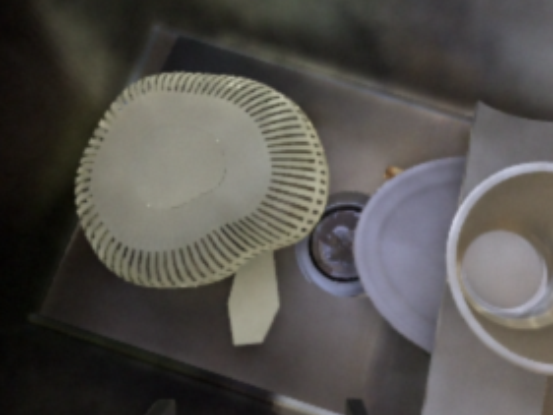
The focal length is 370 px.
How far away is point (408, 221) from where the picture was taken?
0.36 m

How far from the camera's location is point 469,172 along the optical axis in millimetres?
334

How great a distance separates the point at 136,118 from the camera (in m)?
0.29

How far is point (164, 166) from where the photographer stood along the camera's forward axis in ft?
0.89

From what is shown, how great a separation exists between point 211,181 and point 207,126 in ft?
0.14

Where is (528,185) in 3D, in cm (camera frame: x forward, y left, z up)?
(29.2, -20.3, 1.7)

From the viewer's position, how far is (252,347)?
0.36 meters

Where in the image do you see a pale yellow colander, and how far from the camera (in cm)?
[193, 189], 26.6 cm

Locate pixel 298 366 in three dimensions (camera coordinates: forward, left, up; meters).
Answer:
(0.354, -0.021, -0.157)

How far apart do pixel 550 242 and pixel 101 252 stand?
37.5 cm

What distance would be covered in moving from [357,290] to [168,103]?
24.4cm

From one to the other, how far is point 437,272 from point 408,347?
0.262ft

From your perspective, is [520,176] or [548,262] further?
[548,262]

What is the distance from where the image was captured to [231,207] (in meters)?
0.27

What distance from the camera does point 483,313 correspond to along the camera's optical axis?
0.31m

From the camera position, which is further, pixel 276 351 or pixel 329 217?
pixel 329 217

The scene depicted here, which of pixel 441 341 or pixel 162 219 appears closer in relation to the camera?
pixel 162 219

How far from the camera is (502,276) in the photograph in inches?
12.41
